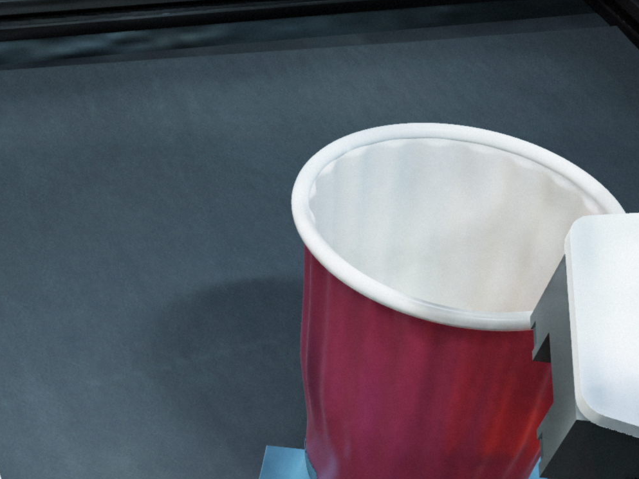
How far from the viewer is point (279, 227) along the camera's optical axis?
0.734 metres

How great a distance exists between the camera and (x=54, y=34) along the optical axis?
2.722 ft

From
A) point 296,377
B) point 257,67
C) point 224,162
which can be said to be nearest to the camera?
point 296,377

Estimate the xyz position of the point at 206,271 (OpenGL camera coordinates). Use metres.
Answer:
(-0.042, -0.012, -0.704)

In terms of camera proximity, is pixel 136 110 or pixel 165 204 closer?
pixel 165 204

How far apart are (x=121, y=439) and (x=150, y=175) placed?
15.8cm

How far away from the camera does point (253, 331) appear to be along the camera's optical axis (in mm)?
678

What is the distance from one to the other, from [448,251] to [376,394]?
80mm

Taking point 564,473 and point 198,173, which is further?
point 198,173

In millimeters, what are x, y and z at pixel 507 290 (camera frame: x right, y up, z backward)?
(60, -16, -611)

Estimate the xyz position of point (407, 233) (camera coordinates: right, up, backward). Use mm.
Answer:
(28, 2, -608)

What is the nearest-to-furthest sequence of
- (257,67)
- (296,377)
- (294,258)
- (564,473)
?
(564,473), (296,377), (294,258), (257,67)

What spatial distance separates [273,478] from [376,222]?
89 millimetres

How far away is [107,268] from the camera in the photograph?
0.696m

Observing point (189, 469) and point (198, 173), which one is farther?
point (198, 173)

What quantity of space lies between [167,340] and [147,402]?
35 mm

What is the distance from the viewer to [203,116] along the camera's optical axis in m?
0.793

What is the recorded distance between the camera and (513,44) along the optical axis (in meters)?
0.883

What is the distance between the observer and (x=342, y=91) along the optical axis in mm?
826

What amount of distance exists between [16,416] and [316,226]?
0.406ft

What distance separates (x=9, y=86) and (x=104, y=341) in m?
0.169

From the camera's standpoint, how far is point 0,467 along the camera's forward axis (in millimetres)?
601

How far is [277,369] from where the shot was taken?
2.172 ft
